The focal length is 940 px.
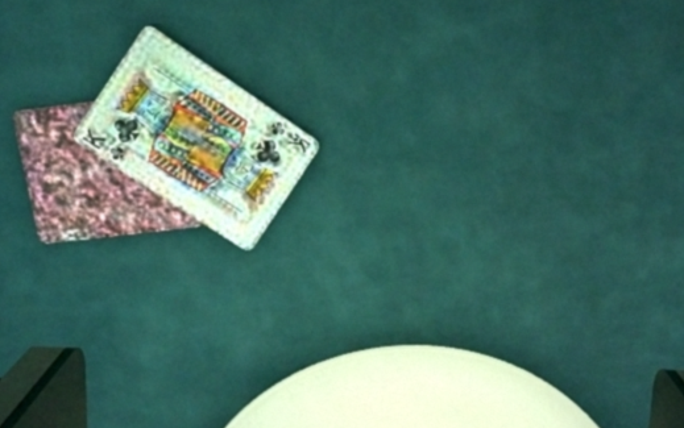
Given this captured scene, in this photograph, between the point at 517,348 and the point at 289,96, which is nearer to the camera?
the point at 289,96

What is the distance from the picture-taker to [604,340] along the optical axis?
40.8 cm

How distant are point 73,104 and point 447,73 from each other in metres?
0.153

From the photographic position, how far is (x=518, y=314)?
0.406 metres

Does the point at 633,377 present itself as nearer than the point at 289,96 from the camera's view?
No

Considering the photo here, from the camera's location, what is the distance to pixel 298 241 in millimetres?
401

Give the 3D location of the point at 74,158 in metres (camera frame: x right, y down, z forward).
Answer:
(-0.110, -0.023, 0.391)

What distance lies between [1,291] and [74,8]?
126mm

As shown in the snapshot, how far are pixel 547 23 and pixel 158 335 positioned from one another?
0.211m

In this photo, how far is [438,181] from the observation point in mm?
392

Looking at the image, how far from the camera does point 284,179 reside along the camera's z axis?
390mm

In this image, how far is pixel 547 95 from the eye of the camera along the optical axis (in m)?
0.382

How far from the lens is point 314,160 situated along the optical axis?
0.392 metres

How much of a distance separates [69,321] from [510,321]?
19.1 centimetres

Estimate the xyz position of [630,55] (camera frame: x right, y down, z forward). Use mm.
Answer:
(116, -64, 377)

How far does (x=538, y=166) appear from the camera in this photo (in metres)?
0.390

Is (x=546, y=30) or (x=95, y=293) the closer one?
(x=546, y=30)
